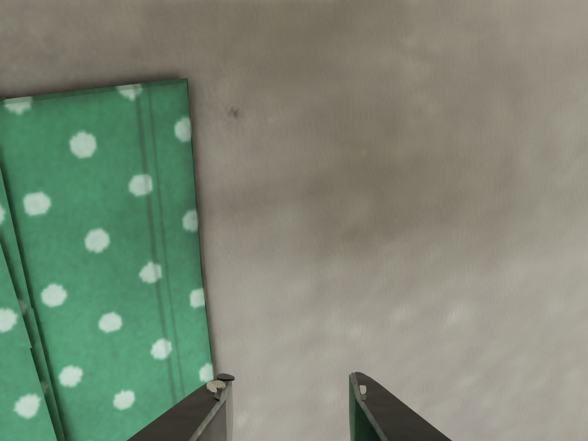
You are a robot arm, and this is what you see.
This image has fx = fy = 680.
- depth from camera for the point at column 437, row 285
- Close to 34.2 cm.
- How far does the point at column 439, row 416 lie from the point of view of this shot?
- Its depth is about 38.2 cm.
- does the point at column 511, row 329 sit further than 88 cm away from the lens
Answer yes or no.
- No
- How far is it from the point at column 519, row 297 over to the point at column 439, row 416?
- Roughly 8.0 cm in a straight line.
